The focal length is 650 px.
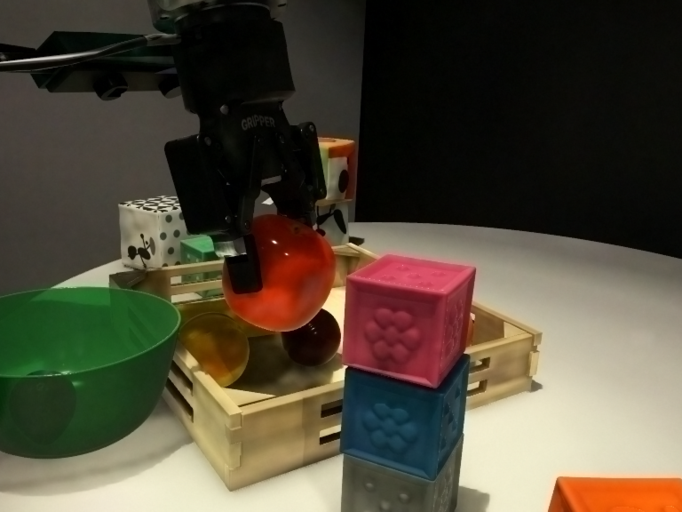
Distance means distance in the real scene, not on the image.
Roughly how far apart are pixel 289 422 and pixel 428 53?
1.25 m

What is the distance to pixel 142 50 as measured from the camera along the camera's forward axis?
0.43 m

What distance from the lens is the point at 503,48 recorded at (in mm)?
1328

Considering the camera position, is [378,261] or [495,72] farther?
[495,72]

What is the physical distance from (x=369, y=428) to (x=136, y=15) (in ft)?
4.05

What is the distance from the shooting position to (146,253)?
79.8 centimetres

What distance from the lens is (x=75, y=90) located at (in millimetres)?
430

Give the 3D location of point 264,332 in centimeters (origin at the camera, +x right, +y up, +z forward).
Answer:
(-7.3, -7.4, 62.6)

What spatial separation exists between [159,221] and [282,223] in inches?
14.59

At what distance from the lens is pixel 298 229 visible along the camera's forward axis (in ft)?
1.49

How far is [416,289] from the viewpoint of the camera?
1.041 feet

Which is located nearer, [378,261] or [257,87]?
[378,261]

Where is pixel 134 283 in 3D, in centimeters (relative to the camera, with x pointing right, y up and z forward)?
(-19.6, -2.6, 62.7)

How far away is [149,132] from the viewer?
142.5cm

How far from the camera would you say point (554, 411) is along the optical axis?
0.53 m

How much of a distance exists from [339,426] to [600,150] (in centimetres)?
90.3

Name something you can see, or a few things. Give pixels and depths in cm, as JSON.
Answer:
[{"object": "pink block", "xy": [407, 335], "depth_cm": 32.6}, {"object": "green bowl", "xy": [106, 335], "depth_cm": 51.7}, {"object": "red fruit", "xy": [297, 296], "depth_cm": 42.9}]

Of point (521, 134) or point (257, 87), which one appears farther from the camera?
point (521, 134)
